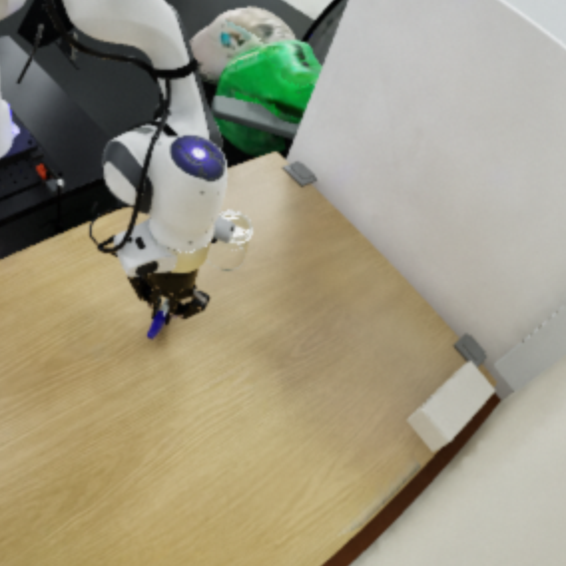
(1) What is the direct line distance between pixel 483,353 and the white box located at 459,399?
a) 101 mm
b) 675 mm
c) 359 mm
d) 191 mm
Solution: d
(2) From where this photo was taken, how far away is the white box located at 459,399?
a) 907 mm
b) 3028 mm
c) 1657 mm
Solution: a
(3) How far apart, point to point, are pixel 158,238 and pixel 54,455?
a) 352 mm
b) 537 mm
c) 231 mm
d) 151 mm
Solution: a
